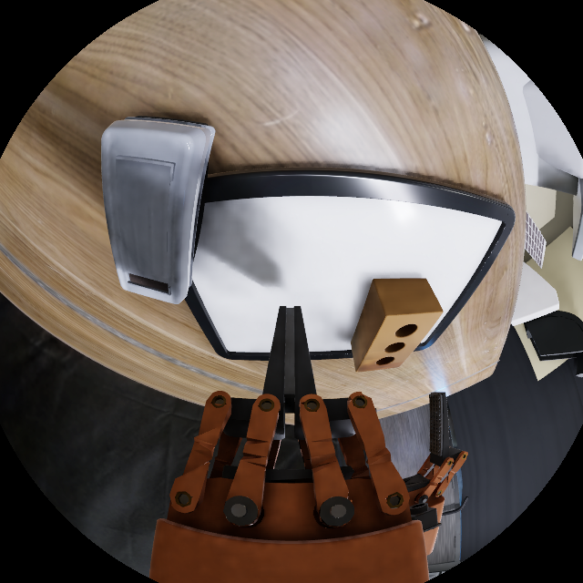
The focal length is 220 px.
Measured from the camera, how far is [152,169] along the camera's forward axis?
0.069 m

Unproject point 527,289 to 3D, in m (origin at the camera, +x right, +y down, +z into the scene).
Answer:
(1.526, -0.015, 0.832)

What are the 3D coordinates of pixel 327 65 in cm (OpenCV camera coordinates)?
(1.8, -11.0, 6.6)

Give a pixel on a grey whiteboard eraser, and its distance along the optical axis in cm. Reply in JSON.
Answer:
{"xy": [156, 243], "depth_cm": 9.7}

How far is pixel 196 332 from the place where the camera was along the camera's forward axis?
0.765 ft

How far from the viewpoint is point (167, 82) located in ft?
0.212

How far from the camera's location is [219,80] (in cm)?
7.0

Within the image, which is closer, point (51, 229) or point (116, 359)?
point (51, 229)

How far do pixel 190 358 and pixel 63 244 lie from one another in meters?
0.228

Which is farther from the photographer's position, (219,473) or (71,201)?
(71,201)

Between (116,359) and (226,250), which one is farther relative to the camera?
(116,359)

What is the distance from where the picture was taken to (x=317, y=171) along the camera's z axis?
0.333 feet

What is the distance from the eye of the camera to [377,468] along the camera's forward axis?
0.053 meters

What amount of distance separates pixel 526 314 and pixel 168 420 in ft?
5.930

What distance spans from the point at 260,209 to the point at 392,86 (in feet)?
0.348

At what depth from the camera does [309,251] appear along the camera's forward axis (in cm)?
14.7

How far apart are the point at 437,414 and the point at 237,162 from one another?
0.254 m

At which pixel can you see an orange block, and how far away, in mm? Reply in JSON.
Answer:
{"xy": [403, 320], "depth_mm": 145}

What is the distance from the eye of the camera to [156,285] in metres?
0.120
